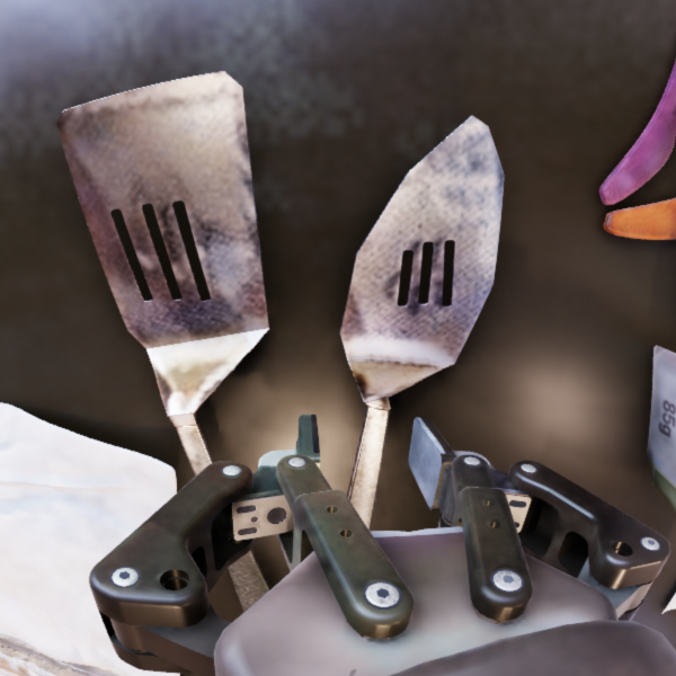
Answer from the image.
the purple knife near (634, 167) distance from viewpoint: 159 millimeters
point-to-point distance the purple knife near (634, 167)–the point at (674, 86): 69 millimeters
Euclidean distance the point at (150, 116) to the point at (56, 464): 159 millimeters
